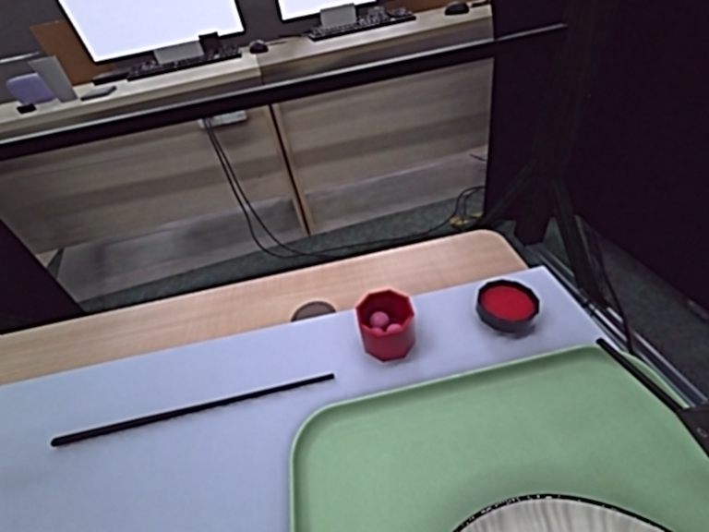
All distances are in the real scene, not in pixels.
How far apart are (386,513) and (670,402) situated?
0.166 metres

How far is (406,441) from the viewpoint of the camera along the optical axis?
0.745 ft

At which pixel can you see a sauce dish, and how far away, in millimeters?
[510,309], 282 millimeters

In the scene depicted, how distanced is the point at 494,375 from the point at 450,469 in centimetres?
7.6

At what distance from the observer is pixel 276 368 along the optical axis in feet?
0.956

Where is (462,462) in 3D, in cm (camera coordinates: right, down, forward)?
(7.2, 13.0, 21.2)

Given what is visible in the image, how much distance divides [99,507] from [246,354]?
0.465 ft

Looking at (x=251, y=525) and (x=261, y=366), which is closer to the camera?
(x=251, y=525)

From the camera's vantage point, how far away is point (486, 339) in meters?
0.281

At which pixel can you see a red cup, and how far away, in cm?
(385, 343), 26.0 cm

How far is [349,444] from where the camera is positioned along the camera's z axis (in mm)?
231

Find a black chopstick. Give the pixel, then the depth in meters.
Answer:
(606, 347), 0.184 meters

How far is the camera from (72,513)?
229 mm

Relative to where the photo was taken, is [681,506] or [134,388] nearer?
[681,506]

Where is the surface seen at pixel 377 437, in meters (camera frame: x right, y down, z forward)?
(0.016, 0.124, 0.232)

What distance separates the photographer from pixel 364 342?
276 millimetres

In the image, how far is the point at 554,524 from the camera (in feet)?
0.552

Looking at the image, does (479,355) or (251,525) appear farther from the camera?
(479,355)

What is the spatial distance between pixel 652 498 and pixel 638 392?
6.7 centimetres

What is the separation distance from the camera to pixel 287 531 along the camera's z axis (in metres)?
0.203
